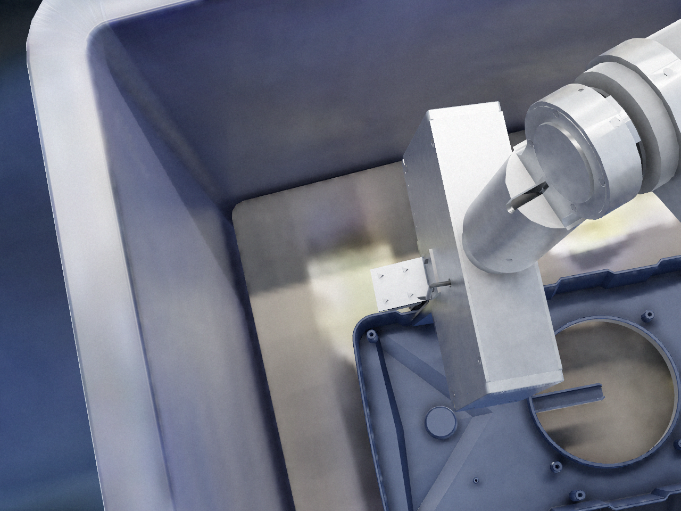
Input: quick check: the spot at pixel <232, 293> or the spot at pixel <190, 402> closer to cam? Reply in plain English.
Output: Going with the spot at pixel <190, 402>.
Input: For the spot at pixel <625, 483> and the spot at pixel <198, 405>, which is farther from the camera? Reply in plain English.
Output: The spot at pixel <625, 483> is further away.
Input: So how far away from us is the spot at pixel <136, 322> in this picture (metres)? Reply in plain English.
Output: Roughly 0.562 m from the viewpoint.
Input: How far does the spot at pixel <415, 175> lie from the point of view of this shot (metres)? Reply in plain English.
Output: I'd estimate 0.674 m.
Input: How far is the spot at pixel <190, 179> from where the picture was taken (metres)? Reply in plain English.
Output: Estimated at 0.798 m.
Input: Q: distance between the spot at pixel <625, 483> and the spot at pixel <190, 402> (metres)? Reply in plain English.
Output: Estimated: 0.324 m.
